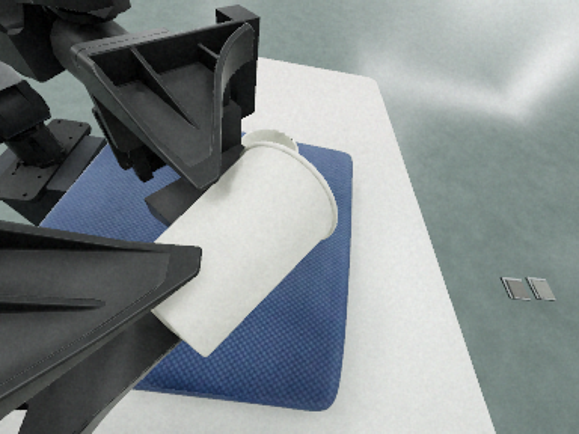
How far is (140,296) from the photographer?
95mm

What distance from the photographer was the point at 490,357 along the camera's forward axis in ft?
3.524

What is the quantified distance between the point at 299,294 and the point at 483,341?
1.223 m

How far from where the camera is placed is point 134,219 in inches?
14.84

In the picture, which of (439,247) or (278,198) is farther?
(439,247)

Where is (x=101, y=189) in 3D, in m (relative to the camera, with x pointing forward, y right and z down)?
(0.398, -0.274, -0.041)

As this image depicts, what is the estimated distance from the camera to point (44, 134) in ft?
1.512

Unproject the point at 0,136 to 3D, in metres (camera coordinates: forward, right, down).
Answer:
(0.415, -0.432, -0.121)

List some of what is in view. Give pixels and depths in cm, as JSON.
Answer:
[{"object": "white cup", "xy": [243, 241], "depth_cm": 11.8}]

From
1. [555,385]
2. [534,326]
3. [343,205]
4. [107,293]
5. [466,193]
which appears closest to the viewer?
[107,293]

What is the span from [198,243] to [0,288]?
61 mm

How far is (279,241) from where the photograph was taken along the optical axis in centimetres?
12.7

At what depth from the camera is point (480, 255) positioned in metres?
1.358

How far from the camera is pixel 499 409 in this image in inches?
38.32

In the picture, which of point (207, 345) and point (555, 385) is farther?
point (555, 385)

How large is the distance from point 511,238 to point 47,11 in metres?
1.945

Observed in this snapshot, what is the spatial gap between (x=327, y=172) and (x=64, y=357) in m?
0.434

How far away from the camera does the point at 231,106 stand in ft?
0.726
